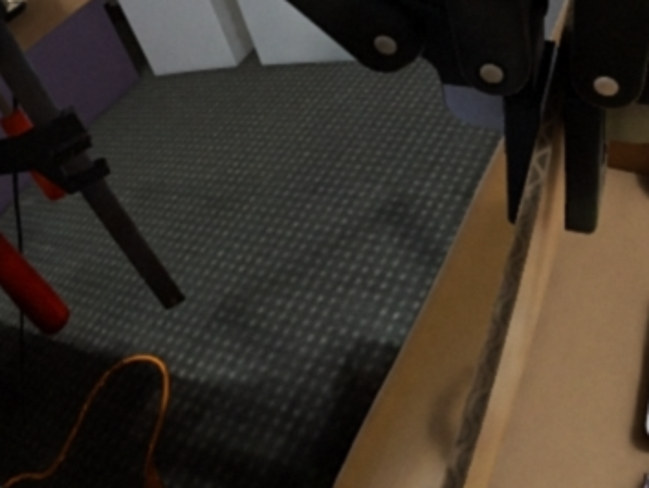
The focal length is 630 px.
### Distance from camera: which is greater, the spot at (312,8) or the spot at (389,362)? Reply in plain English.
Between the spot at (312,8) and the spot at (389,362), the object deeper in the scene is the spot at (389,362).

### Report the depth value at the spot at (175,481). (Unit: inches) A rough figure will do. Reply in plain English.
From the lens, the spot at (175,481) is about 37 inches away.

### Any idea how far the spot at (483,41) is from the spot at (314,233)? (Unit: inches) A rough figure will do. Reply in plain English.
The vector from the spot at (483,41) to the spot at (314,233) has a length of 46 inches.

